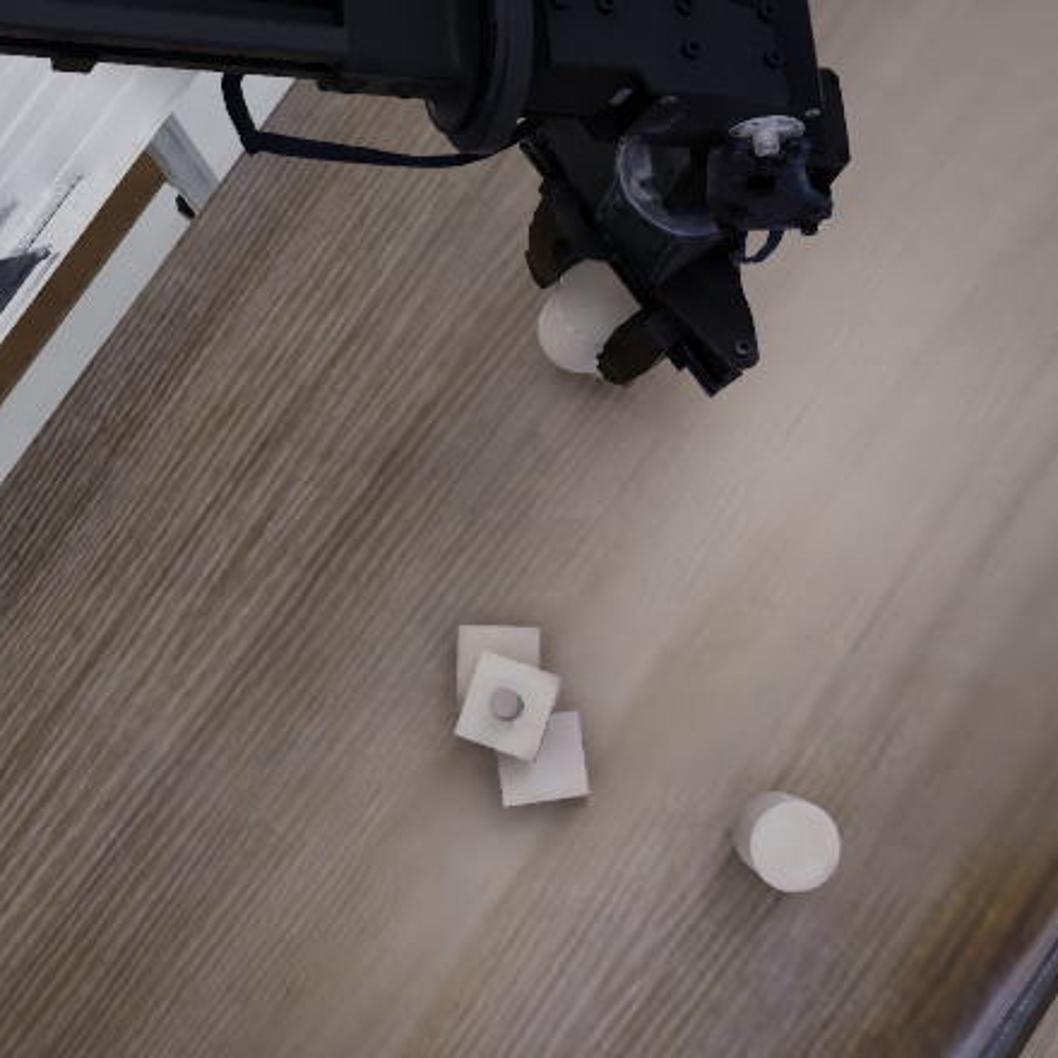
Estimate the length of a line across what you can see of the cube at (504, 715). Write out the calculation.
Real size ≈ 3.0 cm
Endpoints: (494, 749), (522, 663)
Apparent size = √((522 - 494)² + (749 - 663)²) = 90 px
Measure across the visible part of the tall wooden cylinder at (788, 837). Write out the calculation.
Real size ≈ 2.9 cm
Endpoints: (755, 871), (818, 808)
Apparent size = √((818 - 755)² + (871 - 808)²) = 89 px
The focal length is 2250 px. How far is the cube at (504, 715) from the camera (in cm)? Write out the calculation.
Depth = focal length × real size / apparent size = 2250 × 3.0 / 90 = 75.0 cm
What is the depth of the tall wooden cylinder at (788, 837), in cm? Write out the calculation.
Depth = focal length × real size / apparent size = 2250 × 2.9 / 89 = 73.3 cm
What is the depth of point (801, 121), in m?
0.567
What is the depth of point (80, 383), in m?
0.811
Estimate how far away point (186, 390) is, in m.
0.813
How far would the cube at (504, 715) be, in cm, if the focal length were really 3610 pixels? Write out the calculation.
Depth = focal length × real size / apparent size = 3610 × 3.0 / 90 = 120.3 cm
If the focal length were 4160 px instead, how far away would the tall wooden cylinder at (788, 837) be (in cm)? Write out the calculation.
Depth = focal length × real size / apparent size = 4160 × 2.9 / 89 = 135.6 cm
